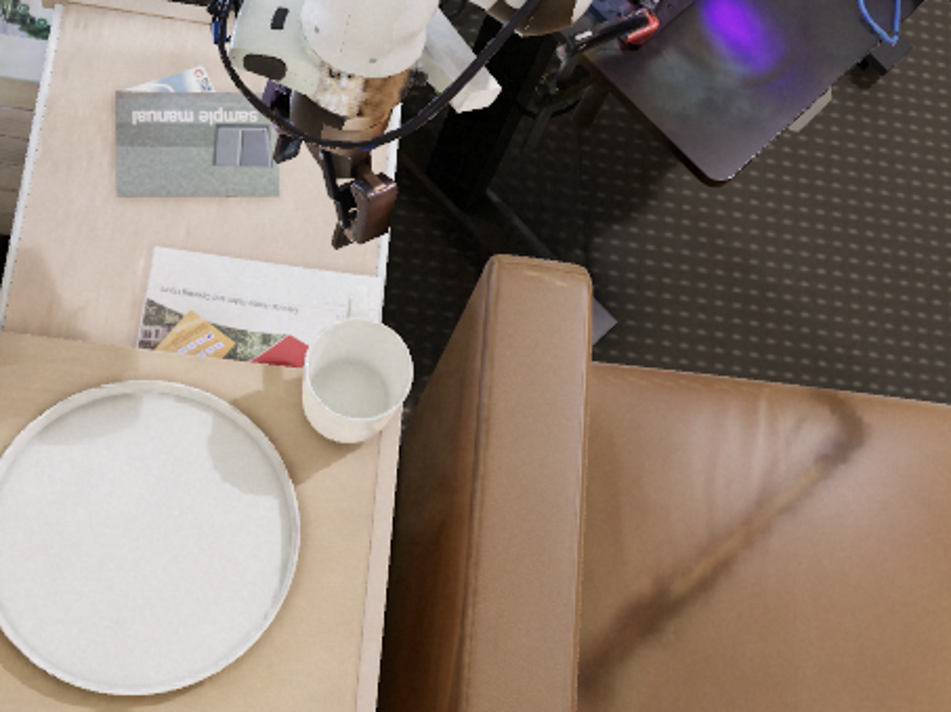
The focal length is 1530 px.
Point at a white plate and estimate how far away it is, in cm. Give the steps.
Pixel: (106, 488)
Edge pixels: (137, 380), (137, 694)
Size in the image = 694 − 380 = 314 px
Real size ≈ 26.6 cm
Distance from the camera = focal length × real size / size in the image = 1530 × 26.6 / 314 = 129.6 cm
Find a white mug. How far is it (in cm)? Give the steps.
Pixel: (378, 381)
Edge pixels: (316, 428), (389, 327)
Size in the image = √((389 − 316)² + (428 − 327)²) = 125 px
Real size ≈ 11.0 cm
Distance from the camera = focal length × real size / size in the image = 1530 × 11.0 / 125 = 134.6 cm
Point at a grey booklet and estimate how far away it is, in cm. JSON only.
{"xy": [215, 148], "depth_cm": 146.7}
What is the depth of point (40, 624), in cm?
124.9
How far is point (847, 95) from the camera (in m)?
2.473
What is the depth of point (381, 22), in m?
0.996
